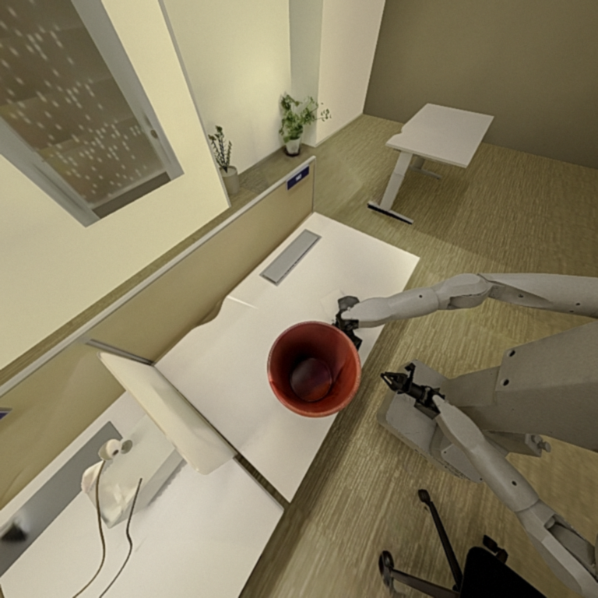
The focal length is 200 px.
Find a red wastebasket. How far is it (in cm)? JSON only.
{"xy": [313, 365], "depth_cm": 91.7}
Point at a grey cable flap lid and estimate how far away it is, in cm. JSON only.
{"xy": [298, 251], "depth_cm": 128.5}
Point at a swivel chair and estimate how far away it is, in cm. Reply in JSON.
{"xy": [497, 580], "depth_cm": 78.4}
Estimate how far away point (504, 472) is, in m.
0.615
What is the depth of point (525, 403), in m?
0.618
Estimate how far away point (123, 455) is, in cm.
63.4
